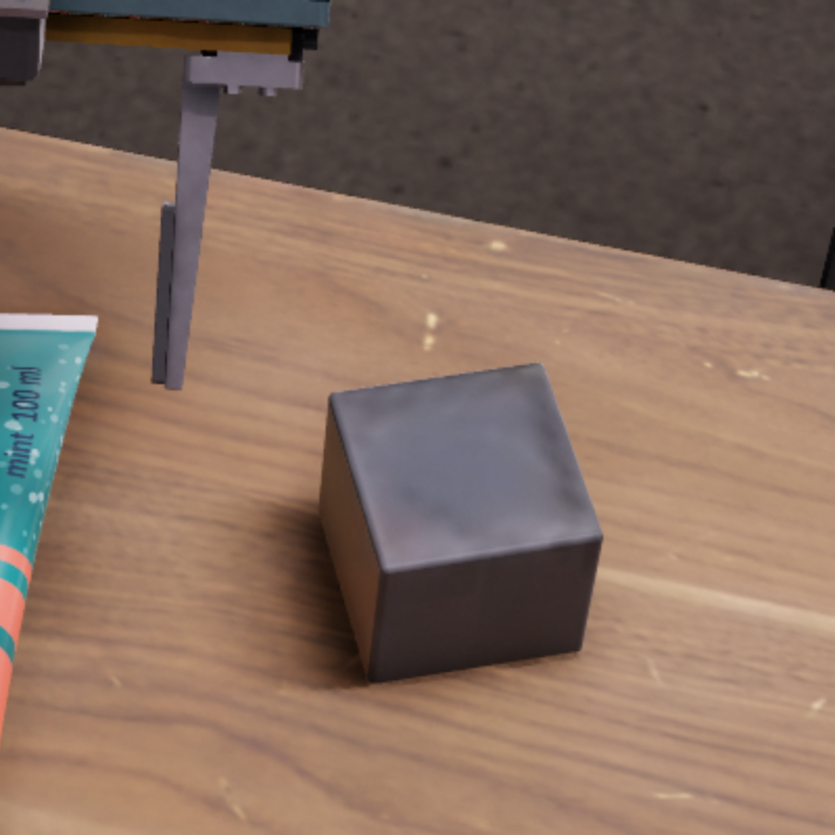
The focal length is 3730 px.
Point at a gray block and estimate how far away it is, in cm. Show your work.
Location: (443, 489)
Edge pixels: (437, 377), (482, 665)
Size in the image = √((482 − 437)² + (665 − 377)²) = 291 px
True size ≈ 7.1 cm
Distance from the camera = focal length × true size ÷ size in the image = 3730 × 7.1 ÷ 291 = 91.0 cm
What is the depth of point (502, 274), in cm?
100.1
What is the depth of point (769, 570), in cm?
94.1
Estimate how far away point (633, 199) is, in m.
2.196
